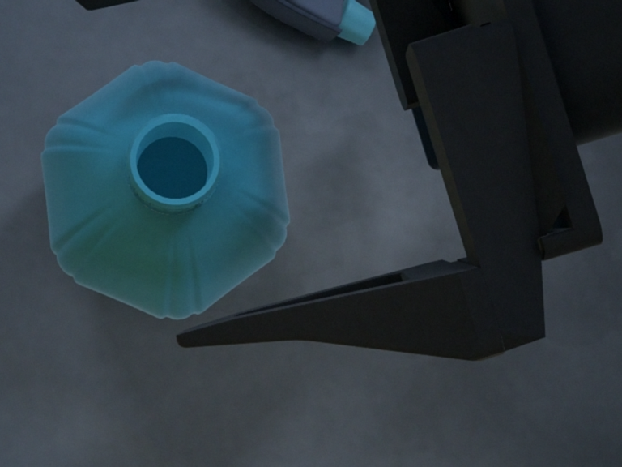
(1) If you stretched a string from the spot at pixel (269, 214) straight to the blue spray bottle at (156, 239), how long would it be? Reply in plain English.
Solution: As the crow flies, the spot at pixel (269, 214) to the blue spray bottle at (156, 239) is 3.9 cm.
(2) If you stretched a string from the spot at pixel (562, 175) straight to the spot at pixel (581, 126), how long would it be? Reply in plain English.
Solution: As the crow flies, the spot at pixel (562, 175) to the spot at pixel (581, 126) is 2.4 cm.
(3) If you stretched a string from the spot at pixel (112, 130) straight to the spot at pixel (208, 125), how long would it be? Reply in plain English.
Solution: As the crow flies, the spot at pixel (112, 130) to the spot at pixel (208, 125) is 2.7 cm.
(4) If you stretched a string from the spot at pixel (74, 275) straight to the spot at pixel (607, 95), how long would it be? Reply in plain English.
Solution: As the crow flies, the spot at pixel (74, 275) to the spot at pixel (607, 95) is 17.0 cm.
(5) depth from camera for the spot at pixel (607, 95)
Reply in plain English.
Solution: The photo places the spot at pixel (607, 95) at a depth of 21.9 cm.
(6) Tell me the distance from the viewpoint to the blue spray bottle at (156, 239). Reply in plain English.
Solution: Seen from the camera, the blue spray bottle at (156, 239) lies at a depth of 26.4 cm.
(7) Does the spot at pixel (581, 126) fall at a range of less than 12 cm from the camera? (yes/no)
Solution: no
